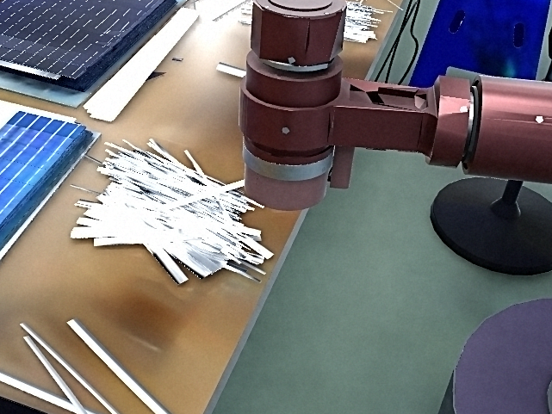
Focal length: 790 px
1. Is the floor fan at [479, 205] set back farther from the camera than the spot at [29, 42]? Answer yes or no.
Yes
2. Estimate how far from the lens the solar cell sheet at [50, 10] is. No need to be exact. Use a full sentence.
From the lens, the solar cell sheet at [50, 10] is about 118 cm away.
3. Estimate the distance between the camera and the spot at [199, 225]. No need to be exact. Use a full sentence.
The spot at [199, 225] lies at roughly 86 cm from the camera.
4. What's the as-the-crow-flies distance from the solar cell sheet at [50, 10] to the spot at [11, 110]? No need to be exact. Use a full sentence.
The straight-line distance between the solar cell sheet at [50, 10] and the spot at [11, 110] is 27 cm.
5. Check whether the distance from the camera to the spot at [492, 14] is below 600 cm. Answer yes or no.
Yes
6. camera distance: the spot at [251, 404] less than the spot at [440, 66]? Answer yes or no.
Yes
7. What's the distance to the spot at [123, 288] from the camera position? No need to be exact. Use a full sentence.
The spot at [123, 288] sits 79 cm from the camera.
